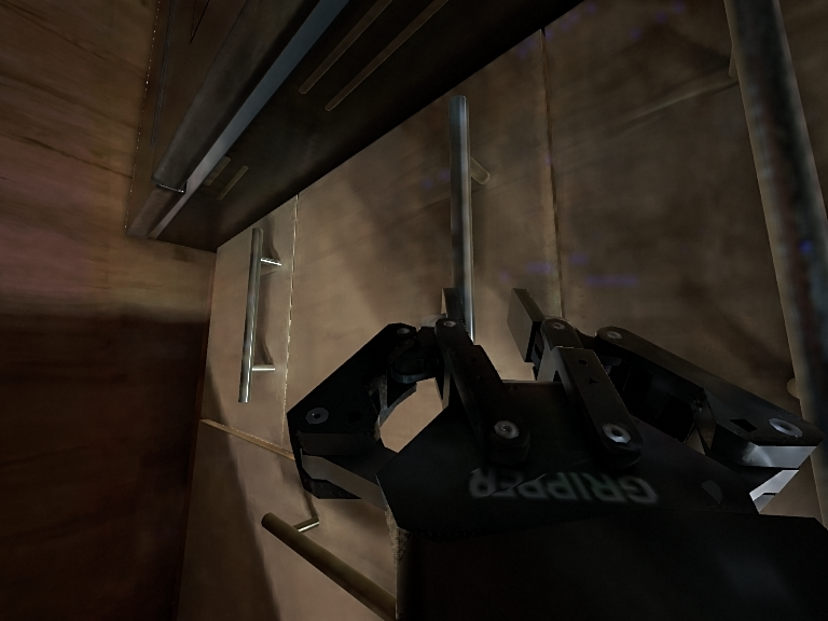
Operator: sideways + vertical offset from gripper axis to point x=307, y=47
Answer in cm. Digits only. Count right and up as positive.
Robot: [-11.8, 14.0]
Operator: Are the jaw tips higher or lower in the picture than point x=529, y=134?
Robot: lower
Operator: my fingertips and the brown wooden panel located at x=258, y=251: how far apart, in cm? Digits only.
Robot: 31.4
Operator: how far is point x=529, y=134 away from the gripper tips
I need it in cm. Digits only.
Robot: 11.2
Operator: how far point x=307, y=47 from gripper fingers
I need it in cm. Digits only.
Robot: 22.7
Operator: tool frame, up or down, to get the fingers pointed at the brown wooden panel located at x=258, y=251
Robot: down
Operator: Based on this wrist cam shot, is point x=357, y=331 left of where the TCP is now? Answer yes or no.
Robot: yes
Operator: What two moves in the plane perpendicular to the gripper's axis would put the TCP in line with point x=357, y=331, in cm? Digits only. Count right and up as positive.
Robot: [-9.0, -7.0]
